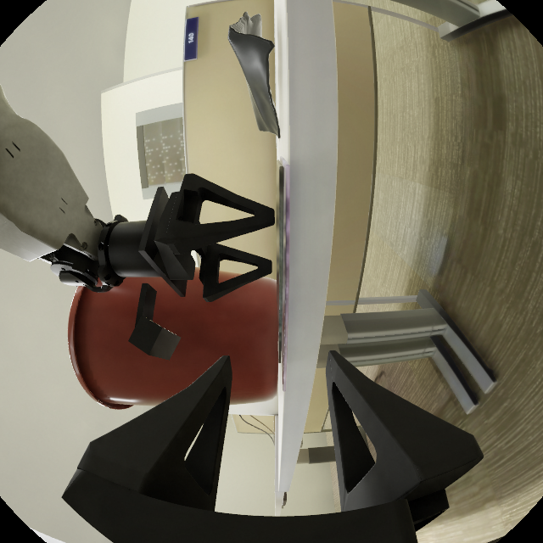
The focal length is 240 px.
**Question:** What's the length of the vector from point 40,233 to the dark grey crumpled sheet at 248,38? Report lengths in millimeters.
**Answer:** approx 235 millimetres

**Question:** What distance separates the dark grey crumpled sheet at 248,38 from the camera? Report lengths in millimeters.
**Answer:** The dark grey crumpled sheet at 248,38 sits about 133 millimetres away.

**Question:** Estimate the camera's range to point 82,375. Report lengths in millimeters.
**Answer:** It's roughly 261 millimetres from the lens.

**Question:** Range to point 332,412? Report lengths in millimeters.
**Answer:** About 90 millimetres from the camera.

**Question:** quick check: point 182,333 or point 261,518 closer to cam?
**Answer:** Point 261,518 is nearer the lens.

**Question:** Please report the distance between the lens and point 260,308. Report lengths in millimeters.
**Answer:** 310 millimetres, roughly.

